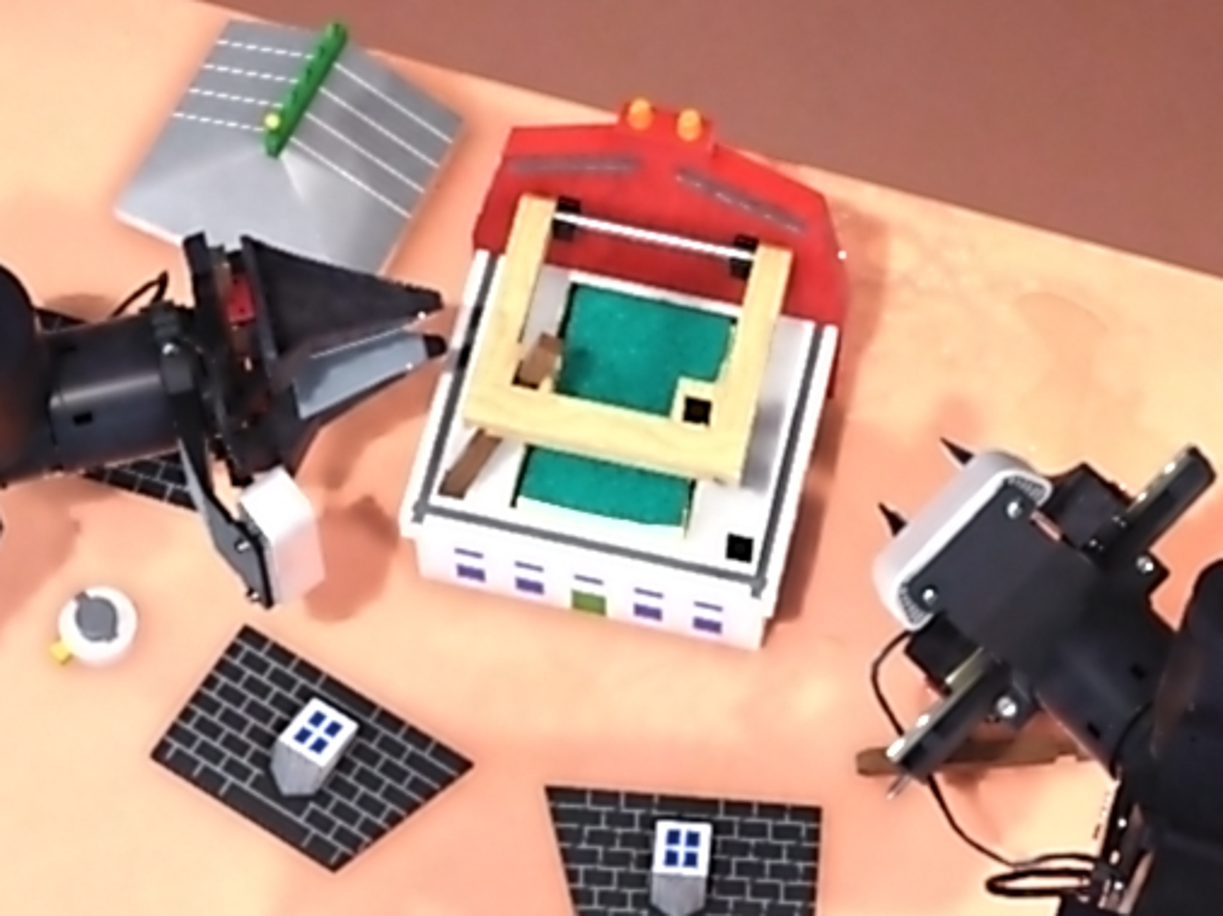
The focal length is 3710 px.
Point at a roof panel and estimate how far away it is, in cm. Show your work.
Location: (317, 801)
Opposite edges: (197, 689), (405, 819)
Apparent size = sqrt((405 - 197)^2 + (819 - 689)^2) = 245 px
Physical size: about 10.6 cm
Distance from the camera = focal length * physical size / apparent size = 3710 * 10.6 / 245 = 160.5 cm
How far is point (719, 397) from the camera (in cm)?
149.7
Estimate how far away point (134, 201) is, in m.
1.664
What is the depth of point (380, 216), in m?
1.666
